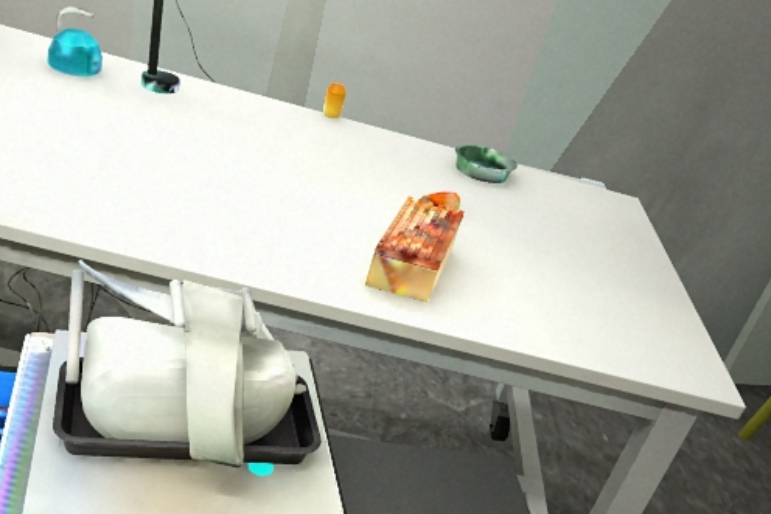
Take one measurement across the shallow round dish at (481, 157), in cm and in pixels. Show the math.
True size ~ 12.2 cm
Edges: (457, 155), (511, 173)
Apparent size = sqrt((511 - 457)**2 + (173 - 155)**2) = 57 px
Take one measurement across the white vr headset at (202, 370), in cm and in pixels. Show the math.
True size ~ 22.0 cm
Edges: (68, 348), (306, 388)
Apparent size = sqrt((306 - 68)**2 + (388 - 348)**2) = 241 px
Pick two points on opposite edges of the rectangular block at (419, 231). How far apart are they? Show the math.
True size ~ 10.1 cm
Edges: (390, 224), (452, 241)
Apparent size = sqrt((452 - 390)**2 + (241 - 224)**2) = 64 px
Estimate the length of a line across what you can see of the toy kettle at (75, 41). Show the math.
True size ~ 9.6 cm
Edges: (51, 41), (97, 41)
Apparent size = 97 - 51 = 46 px
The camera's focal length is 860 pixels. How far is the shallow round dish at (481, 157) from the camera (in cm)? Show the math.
Distance = focal length * true size / apparent size = 860 * 12.2 / 57 = 184.1 cm
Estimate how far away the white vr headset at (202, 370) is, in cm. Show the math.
Distance = focal length * true size / apparent size = 860 * 22.0 / 241 = 78.5 cm
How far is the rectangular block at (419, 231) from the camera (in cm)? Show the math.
Distance = focal length * true size / apparent size = 860 * 10.1 / 64 = 135.7 cm
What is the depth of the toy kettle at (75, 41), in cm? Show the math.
Distance = focal length * true size / apparent size = 860 * 9.6 / 46 = 179.5 cm
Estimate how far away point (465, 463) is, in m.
1.052
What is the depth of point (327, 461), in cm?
80.5
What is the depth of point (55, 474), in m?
0.723
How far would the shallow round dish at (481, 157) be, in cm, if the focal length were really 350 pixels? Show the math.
Distance = focal length * true size / apparent size = 350 * 12.2 / 57 = 74.9 cm
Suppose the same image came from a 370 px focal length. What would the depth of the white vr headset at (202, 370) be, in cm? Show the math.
Distance = focal length * true size / apparent size = 370 * 22.0 / 241 = 33.8 cm
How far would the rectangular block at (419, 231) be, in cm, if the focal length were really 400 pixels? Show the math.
Distance = focal length * true size / apparent size = 400 * 10.1 / 64 = 63.1 cm
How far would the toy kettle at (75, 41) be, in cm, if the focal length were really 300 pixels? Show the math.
Distance = focal length * true size / apparent size = 300 * 9.6 / 46 = 62.6 cm
